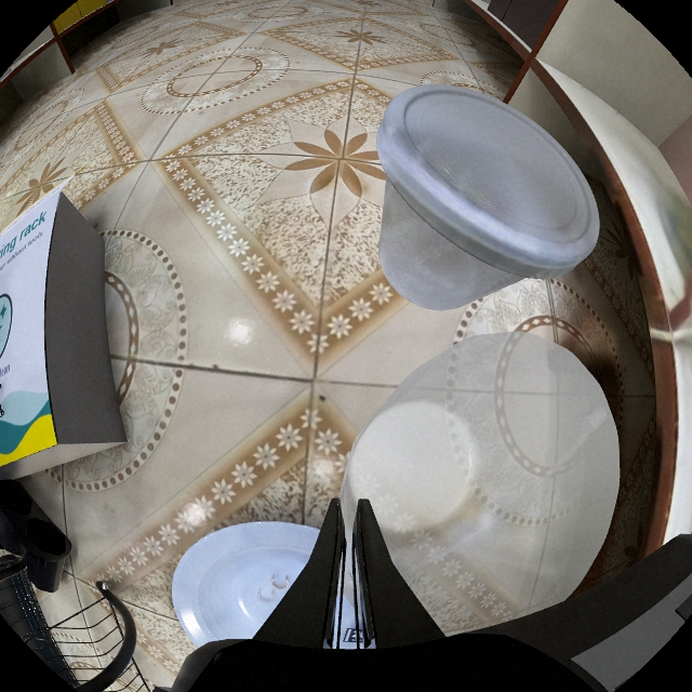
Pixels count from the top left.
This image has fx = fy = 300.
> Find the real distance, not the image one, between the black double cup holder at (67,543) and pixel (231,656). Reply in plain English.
The distance from the black double cup holder at (67,543) to pixel (231,656) is 40.4 cm.
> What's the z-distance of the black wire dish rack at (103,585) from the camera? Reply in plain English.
In camera coordinates, the black wire dish rack at (103,585) has a depth of 16.8 cm.
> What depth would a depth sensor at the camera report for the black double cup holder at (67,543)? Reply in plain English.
The range from the camera to the black double cup holder at (67,543) is 17.9 cm.
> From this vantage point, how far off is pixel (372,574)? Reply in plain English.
From the look of it, pixel (372,574) is 6.7 cm from the camera.
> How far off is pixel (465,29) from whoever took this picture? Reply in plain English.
From the viewpoint of this photo, pixel (465,29) is 62.0 cm away.
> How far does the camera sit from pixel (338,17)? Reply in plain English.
The estimated depth of pixel (338,17) from the camera is 51.3 cm.
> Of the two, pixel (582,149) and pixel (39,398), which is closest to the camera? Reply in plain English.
Of pixel (582,149) and pixel (39,398), the one in front from the camera's view is pixel (39,398).
